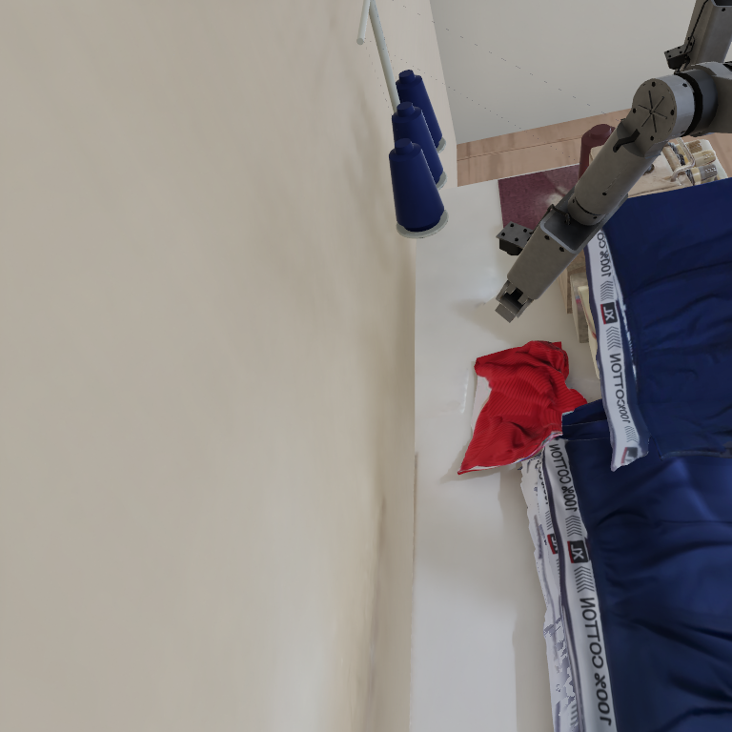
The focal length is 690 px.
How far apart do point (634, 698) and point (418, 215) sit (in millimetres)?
679

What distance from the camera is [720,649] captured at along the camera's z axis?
2.144ft

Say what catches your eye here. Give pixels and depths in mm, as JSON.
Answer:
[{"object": "navy blue shorts", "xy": [555, 561], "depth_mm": 751}, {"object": "navy thread cone", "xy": [415, 178], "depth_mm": 988}, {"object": "red ribbed garment", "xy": [505, 420], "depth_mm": 921}]

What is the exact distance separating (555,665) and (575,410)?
0.334 meters

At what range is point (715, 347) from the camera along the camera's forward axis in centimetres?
85.8

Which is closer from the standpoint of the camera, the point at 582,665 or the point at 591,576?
the point at 582,665

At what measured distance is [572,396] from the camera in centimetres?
90.5

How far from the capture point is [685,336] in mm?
864

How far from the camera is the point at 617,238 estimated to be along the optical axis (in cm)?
84.3

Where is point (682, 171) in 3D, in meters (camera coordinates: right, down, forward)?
(0.418, -0.257, 0.906)

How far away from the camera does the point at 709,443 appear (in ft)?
2.581

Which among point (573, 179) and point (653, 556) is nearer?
point (653, 556)

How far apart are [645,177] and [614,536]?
47.1cm

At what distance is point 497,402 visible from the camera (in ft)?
3.116

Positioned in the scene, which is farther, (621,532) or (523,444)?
(523,444)

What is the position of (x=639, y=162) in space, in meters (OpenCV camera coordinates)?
(0.213, -0.159, 0.535)

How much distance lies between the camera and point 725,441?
30.89 inches

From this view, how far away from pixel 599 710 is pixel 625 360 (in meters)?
0.421
